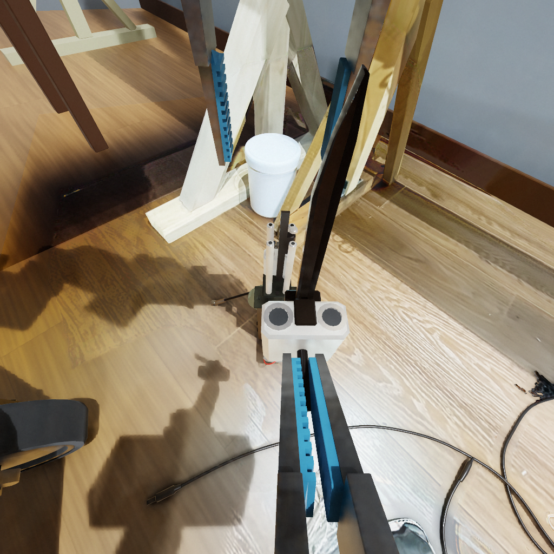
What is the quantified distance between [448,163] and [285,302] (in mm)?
901

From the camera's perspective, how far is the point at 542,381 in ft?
1.418

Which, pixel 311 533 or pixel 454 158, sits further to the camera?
pixel 454 158

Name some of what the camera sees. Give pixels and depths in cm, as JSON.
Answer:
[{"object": "black cable", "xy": [467, 464], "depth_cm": 36.1}, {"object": "white block", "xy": [303, 328], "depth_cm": 10.0}, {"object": "tufting gun", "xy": [279, 260], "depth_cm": 28.4}]

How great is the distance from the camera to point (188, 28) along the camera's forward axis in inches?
3.78

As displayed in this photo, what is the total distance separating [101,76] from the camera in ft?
3.341

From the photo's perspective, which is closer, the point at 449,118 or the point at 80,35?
the point at 449,118

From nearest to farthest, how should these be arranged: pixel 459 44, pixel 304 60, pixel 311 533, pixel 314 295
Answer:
1. pixel 314 295
2. pixel 311 533
3. pixel 304 60
4. pixel 459 44

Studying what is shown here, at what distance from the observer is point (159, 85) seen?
0.994m

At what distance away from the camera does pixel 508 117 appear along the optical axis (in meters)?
0.613

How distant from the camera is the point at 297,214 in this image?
0.563 meters

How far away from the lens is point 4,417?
0.240 metres

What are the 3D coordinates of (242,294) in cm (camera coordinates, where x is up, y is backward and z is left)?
(-3.2, -44.5, 6.3)

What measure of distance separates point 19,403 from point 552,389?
75.5 centimetres

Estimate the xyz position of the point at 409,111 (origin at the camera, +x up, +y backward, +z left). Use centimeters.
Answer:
(33.1, -49.6, -26.5)

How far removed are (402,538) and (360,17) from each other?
0.504 m

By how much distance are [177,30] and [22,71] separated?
0.797 m

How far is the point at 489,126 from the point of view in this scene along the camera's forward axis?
0.648m
